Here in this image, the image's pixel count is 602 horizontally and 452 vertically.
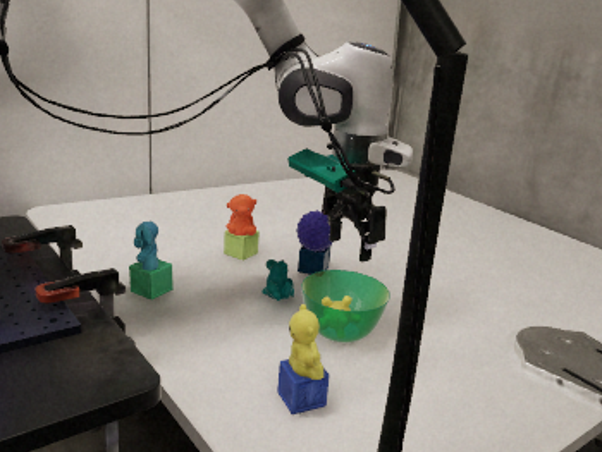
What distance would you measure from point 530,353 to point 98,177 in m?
1.119

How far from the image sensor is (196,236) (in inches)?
53.32

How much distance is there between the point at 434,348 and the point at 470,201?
93.6cm

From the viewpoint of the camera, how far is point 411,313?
47.3cm

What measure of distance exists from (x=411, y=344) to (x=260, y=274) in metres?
0.747

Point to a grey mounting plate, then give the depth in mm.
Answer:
(565, 349), 957 mm

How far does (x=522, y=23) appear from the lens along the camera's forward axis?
5.257 feet

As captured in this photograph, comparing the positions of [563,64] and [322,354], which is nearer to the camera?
[322,354]

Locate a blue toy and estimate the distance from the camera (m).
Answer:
(143,234), 1.010 m

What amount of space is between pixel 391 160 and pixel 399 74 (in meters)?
1.219

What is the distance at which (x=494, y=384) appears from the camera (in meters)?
0.881

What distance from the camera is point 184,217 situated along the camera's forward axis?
146.3 cm

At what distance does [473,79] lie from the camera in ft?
5.788

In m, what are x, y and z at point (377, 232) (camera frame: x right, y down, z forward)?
(0.126, 0.011, 0.924)

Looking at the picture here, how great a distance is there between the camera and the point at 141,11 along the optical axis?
1.435 m

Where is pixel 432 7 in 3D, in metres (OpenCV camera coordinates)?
(0.090, -0.148, 0.387)

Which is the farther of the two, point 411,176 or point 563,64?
point 411,176

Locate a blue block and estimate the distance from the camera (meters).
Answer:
(289, 387), 0.785 meters

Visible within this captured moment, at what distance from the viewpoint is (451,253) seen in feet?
4.528

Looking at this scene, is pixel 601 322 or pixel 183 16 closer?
pixel 601 322

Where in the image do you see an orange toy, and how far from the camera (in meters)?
[239, 201], 1.223 meters
